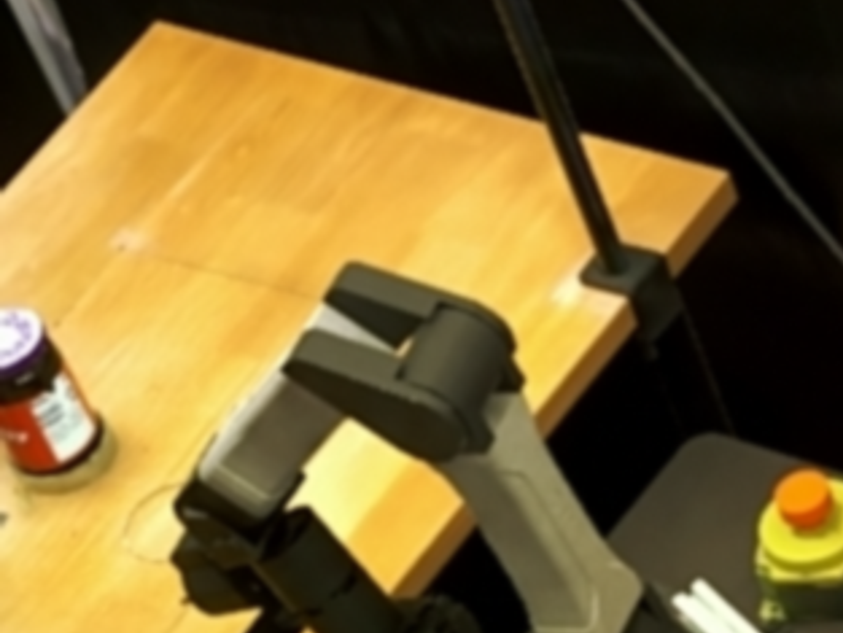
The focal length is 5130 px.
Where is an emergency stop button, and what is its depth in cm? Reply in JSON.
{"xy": [820, 523], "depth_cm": 358.5}
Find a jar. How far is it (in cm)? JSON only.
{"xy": [55, 443], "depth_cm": 385.7}
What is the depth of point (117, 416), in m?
3.935
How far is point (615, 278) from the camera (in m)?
3.878
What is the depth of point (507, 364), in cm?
328.7
